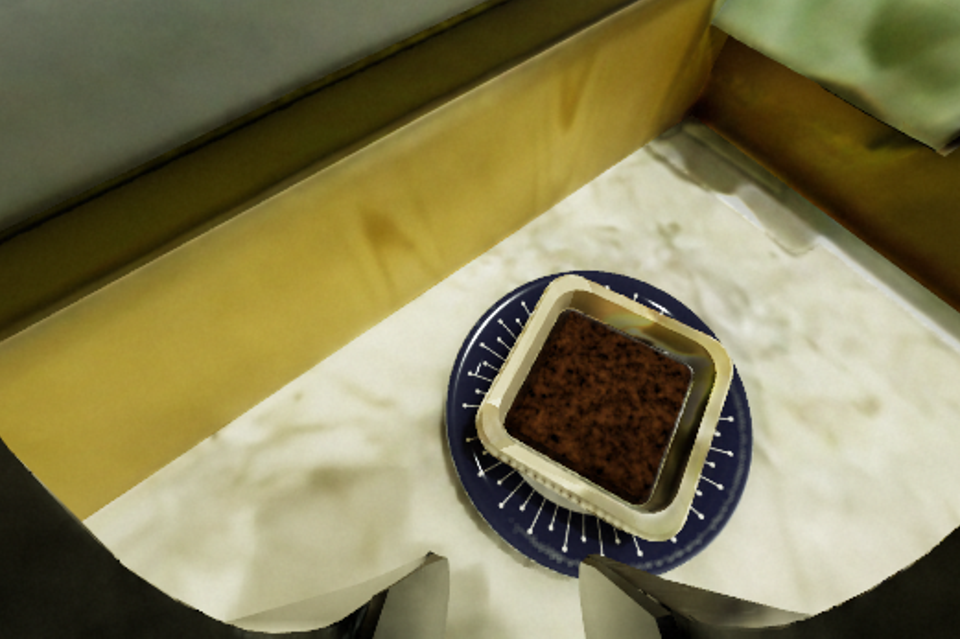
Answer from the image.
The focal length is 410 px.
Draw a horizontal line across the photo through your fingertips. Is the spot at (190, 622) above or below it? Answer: below
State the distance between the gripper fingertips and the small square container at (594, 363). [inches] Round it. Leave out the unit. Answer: 4
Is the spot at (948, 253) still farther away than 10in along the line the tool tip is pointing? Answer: no
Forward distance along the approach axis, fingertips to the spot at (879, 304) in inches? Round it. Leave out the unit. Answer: 6
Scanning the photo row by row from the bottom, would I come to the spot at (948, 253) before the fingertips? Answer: no
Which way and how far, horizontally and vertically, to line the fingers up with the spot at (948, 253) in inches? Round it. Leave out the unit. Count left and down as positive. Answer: -10, -2
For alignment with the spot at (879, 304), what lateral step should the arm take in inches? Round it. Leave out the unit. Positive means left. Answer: -9
